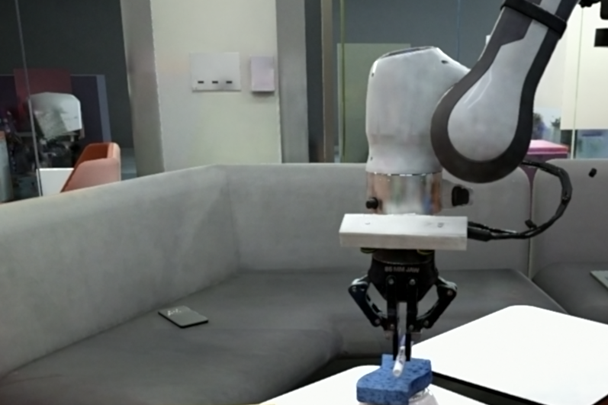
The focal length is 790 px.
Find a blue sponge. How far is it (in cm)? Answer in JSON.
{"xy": [381, 387], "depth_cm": 94.5}
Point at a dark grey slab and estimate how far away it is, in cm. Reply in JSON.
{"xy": [182, 316], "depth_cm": 209.4}
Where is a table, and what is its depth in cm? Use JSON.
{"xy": [499, 362], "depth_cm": 133.1}
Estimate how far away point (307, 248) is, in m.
2.547
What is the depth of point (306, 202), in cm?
251.1
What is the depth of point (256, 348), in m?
1.894
